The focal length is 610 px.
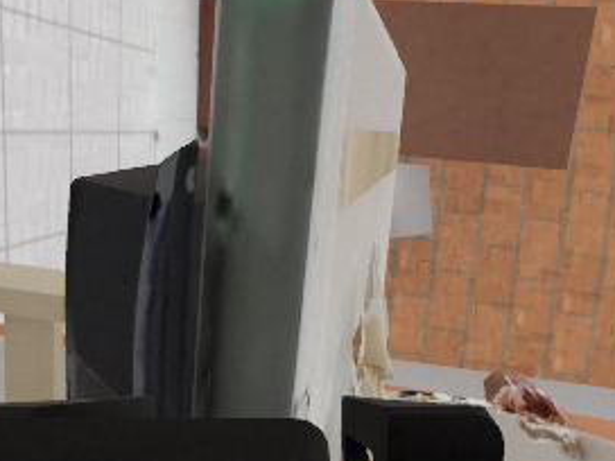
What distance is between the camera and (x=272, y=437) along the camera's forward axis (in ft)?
0.319

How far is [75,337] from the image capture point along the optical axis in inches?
9.86

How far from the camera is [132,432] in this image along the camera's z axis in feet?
0.328

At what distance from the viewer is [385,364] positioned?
15.76 inches

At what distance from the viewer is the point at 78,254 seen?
24.6 cm

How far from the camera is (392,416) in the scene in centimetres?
10.5

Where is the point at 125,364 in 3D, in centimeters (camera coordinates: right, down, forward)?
(-7.4, 5.5, 24.5)

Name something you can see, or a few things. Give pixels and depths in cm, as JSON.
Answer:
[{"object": "flat tan strip", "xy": [349, 148], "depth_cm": 31.9}]

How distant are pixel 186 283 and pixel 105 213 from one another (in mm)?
43

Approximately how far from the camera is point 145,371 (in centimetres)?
22.5

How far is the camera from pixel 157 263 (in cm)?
21.7

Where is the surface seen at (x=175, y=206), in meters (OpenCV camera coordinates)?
(-0.047, -0.008, 0.215)
